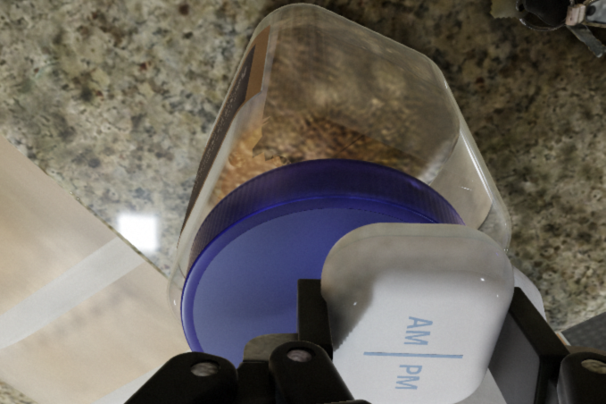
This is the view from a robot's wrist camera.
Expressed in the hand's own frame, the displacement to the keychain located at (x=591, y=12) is 0.118m right, 0.076m up and 0.190m forward.
